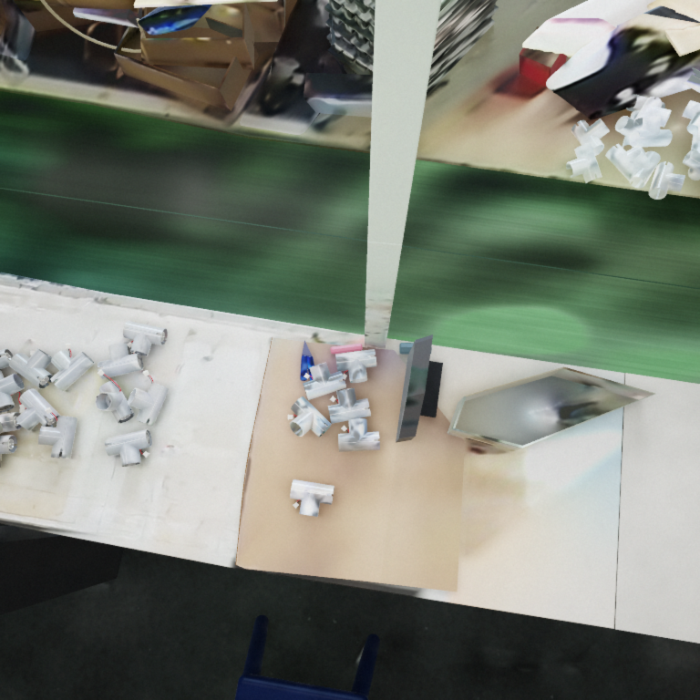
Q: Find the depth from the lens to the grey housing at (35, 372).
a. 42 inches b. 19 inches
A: a
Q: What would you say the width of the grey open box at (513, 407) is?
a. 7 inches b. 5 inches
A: b
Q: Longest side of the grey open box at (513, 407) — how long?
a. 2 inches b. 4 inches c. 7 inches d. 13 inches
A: d
